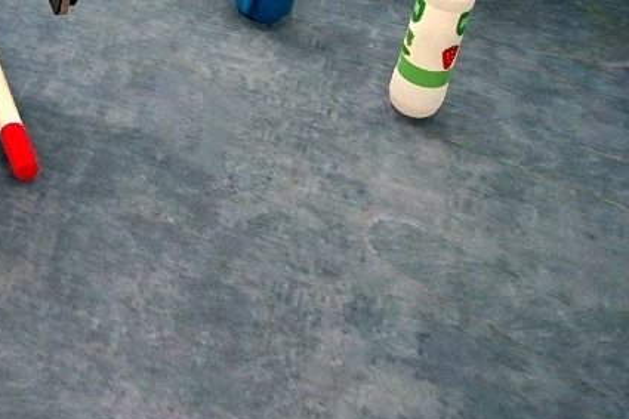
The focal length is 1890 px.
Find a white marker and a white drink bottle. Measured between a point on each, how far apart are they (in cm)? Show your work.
White marker: pixel (3, 104), depth ~ 115.1 cm
White drink bottle: pixel (425, 65), depth ~ 121.7 cm
Offset in the image plane ~ 26.7 cm
Depth offset = 121.7 - 115.1 = 6.6 cm
Straight-line distance = sqrt(offset in the image plane**2 + depth offset**2) = sqrt(26.7**2 + 6.6**2) = 27.5 cm
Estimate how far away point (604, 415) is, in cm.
106.8
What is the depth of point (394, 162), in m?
1.21
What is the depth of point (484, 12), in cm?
136.3
